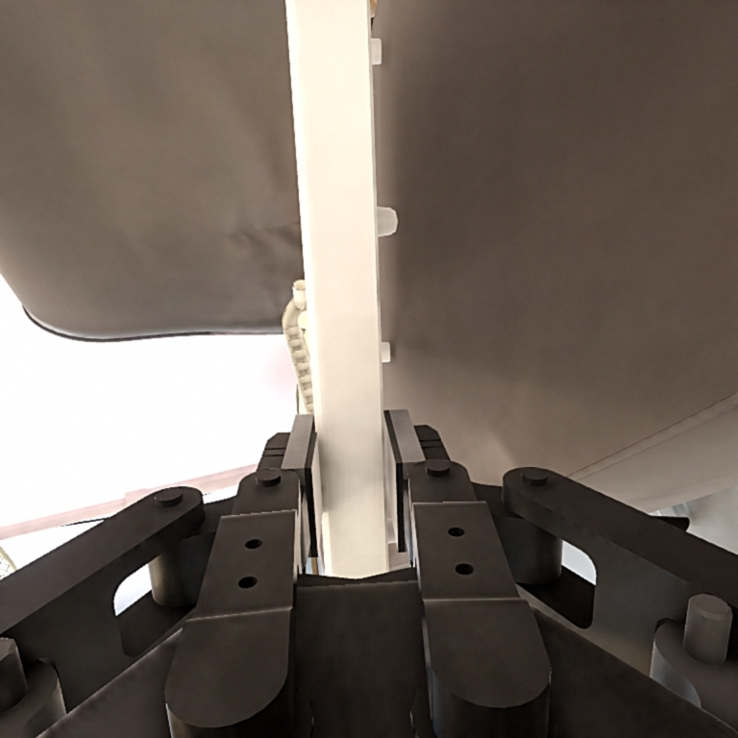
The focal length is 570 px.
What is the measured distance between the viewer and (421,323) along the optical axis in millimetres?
484

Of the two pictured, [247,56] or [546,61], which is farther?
[247,56]

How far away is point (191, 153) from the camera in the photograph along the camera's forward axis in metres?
0.677

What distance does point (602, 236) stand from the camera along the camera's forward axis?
9.63 inches

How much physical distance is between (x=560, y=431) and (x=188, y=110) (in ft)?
1.800

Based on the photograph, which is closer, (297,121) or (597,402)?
(297,121)

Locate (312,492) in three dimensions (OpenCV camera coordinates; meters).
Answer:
(-0.012, 0.027, 0.123)

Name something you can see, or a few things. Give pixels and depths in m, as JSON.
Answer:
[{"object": "white shelf", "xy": [337, 165], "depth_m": 0.122}]

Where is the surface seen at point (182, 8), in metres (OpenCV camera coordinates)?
(-0.177, -0.341, 0.536)

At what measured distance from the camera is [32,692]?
0.074m

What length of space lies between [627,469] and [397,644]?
0.761 feet

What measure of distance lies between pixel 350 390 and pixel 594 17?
20.3 cm

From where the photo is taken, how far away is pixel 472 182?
360 mm

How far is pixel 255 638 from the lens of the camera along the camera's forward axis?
61 millimetres

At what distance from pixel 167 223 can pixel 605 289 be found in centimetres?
66.3

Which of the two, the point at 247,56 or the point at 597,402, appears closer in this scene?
the point at 597,402

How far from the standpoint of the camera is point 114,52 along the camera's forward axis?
564 mm

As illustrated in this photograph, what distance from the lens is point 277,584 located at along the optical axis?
2.92 inches
